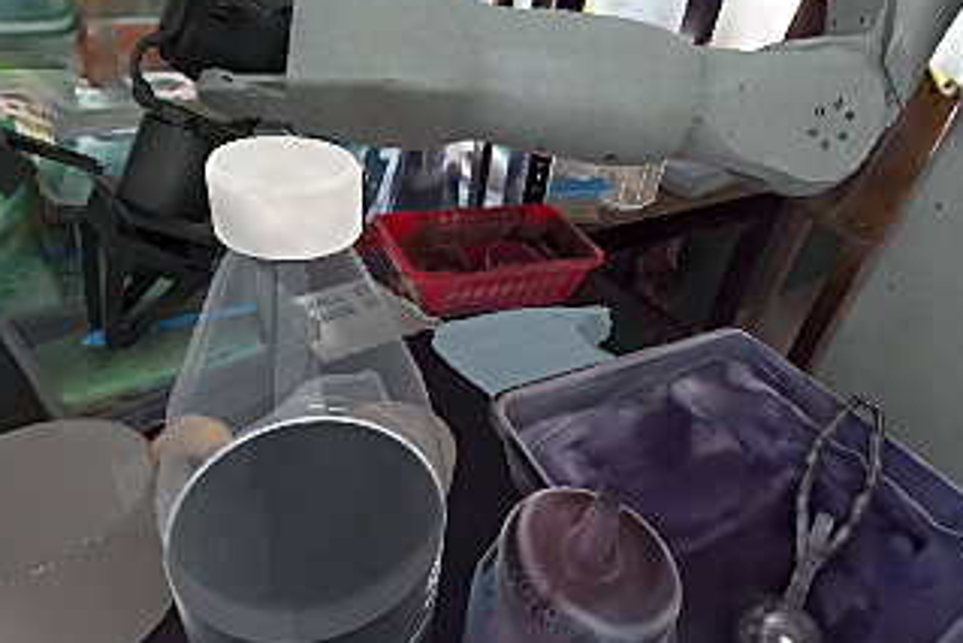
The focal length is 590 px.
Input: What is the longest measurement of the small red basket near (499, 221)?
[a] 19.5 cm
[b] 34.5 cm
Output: a
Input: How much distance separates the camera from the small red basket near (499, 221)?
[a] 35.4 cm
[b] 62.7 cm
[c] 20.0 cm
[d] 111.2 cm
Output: b
